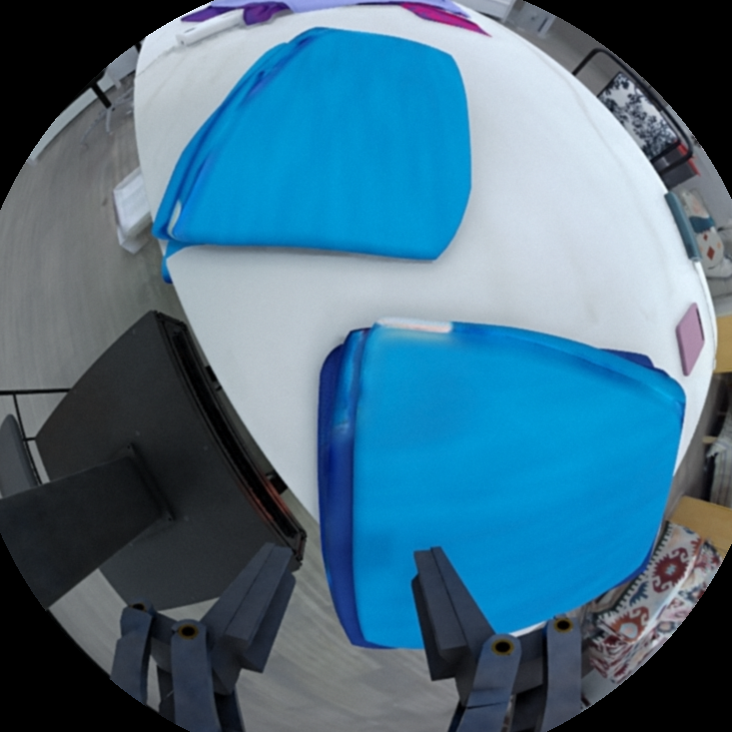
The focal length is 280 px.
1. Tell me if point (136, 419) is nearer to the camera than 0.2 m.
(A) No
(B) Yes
A
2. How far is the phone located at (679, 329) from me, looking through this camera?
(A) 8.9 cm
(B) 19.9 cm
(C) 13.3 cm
B
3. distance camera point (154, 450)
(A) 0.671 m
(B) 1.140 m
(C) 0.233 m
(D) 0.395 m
D
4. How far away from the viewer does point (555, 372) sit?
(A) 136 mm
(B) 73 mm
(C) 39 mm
A
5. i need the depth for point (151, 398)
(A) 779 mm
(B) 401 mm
B
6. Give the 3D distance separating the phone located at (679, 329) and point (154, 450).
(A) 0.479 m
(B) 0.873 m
B
